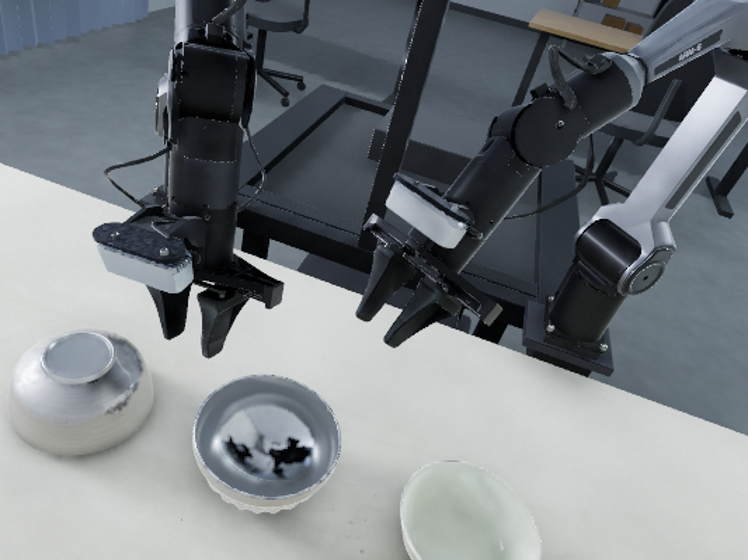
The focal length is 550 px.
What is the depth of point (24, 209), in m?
0.812
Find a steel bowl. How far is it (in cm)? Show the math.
Pixel: (279, 455)
Edge pixels: (192, 444), (341, 444)
Size in the image = 341 − 192 = 149 px
Physical size ≈ 13.6 cm
Depth = focal length × physical size / size in the image = 550 × 13.6 / 149 = 50.2 cm
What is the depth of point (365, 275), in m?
1.309
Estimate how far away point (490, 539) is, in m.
0.522
